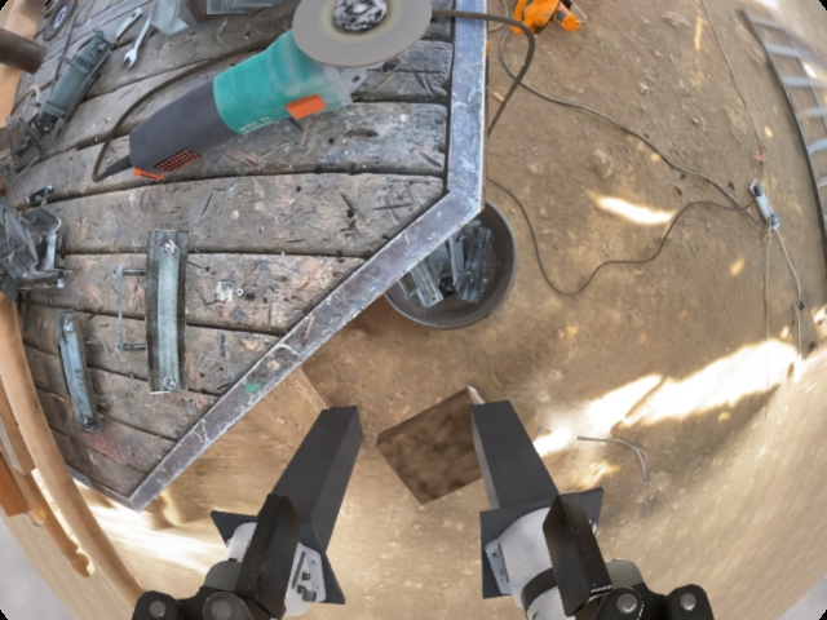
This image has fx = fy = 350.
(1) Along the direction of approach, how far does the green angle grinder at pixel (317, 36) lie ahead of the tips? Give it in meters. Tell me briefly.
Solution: Approximately 0.170 m.
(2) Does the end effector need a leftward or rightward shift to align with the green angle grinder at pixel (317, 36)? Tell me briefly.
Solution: left
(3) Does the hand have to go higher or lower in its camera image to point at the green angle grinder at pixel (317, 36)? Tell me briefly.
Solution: Direction: up.
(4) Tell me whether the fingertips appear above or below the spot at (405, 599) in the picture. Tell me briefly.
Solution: The fingertips appear above the spot at (405, 599) in the picture.
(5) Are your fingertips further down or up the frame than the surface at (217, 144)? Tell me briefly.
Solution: The fingertips are further down in the frame.
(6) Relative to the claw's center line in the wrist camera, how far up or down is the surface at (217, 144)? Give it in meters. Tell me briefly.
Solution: 0.135 m up relative to the gripper axis.
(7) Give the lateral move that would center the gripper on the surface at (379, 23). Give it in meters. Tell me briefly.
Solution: Around 0.027 m left.
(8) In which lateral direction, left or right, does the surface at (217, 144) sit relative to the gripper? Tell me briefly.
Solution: My answer: left.
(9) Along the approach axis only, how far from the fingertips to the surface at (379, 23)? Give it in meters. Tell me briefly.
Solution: The surface at (379, 23) is 0.173 m ahead.
